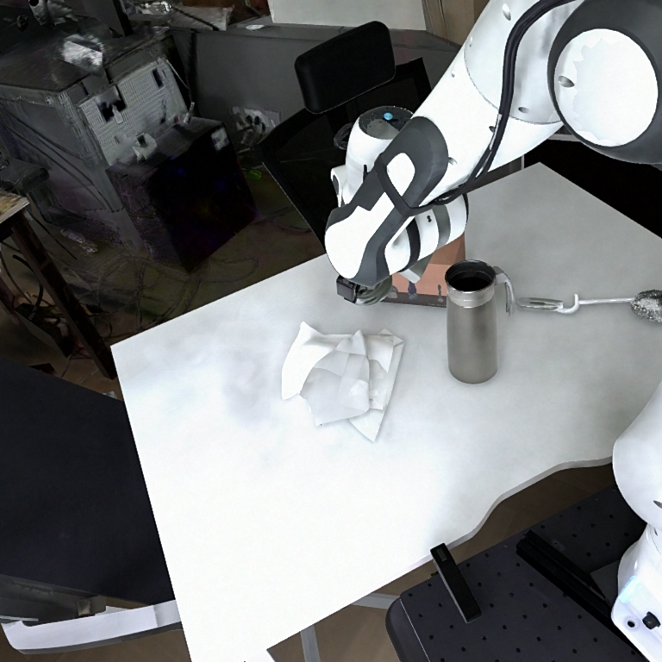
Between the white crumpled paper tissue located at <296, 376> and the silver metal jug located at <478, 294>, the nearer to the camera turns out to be the silver metal jug.
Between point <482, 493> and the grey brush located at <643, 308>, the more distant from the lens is the grey brush located at <643, 308>.
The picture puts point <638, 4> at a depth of thirty-three centimetres.
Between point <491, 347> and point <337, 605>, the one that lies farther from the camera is point <491, 347>.
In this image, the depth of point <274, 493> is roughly one hundred ten centimetres.
